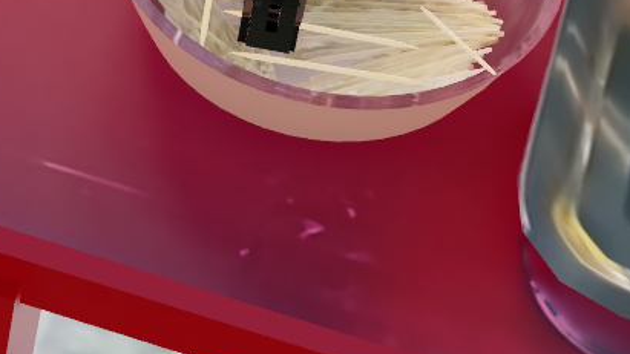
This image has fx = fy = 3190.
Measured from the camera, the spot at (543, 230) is 96.0 cm away.
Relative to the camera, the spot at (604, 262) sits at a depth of 96.6 cm.
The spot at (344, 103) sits 95.2 cm from the camera.
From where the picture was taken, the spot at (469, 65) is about 100.8 cm away.
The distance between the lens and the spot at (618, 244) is 97.7 cm.
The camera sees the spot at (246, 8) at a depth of 96.0 cm.
